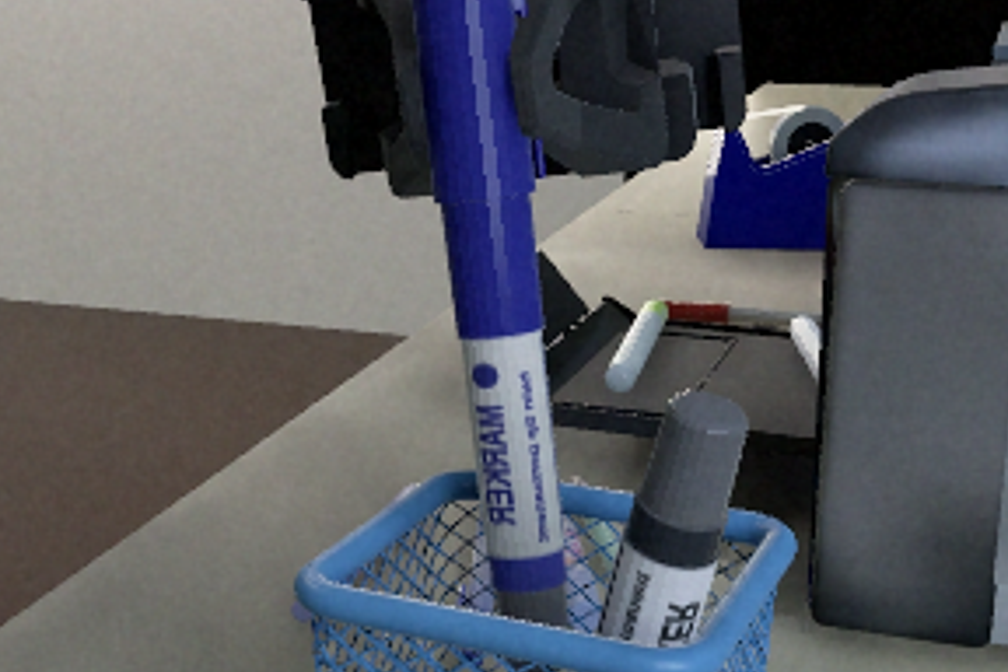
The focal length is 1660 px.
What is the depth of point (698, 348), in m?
0.750
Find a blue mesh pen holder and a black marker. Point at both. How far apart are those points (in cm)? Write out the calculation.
Blue mesh pen holder: pixel (397, 614), depth ≈ 28.6 cm
Black marker: pixel (687, 456), depth ≈ 25.7 cm
Difference across the image ≈ 5.2 cm
Depth difference = 28.6 - 25.7 = 2.9 cm
Distance = sqrt(difference across the image^2 + depth difference^2) = sqrt(5.2^2 + 2.9^2) = 6.0 cm
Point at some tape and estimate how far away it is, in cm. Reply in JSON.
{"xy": [789, 127], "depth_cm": 113.1}
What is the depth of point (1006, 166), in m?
0.460
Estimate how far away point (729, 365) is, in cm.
72.1
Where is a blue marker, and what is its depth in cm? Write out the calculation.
Pixel: (526, 477)
Edges: (469, 419), (549, 410)
Size in the image = sqrt((549 - 469)^2 + (419 - 410)^2) = 81 px
Actual size ≈ 1.6 cm
Distance = focal length * actual size / size in the image = 1660 * 1.6 / 81 = 32.8 cm
